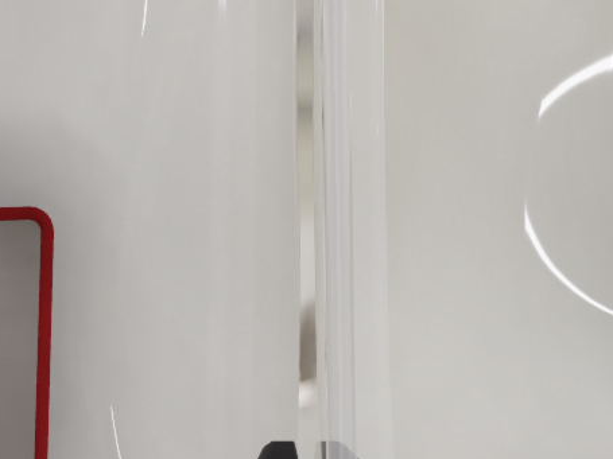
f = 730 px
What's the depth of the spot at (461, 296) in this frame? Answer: Approx. 0.23 m
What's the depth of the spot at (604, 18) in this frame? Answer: Approx. 0.27 m
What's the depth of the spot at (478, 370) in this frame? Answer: Approx. 0.22 m
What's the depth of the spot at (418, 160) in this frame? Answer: Approx. 0.23 m
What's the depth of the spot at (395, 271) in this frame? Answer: Approx. 0.22 m
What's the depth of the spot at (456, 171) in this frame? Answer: Approx. 0.24 m
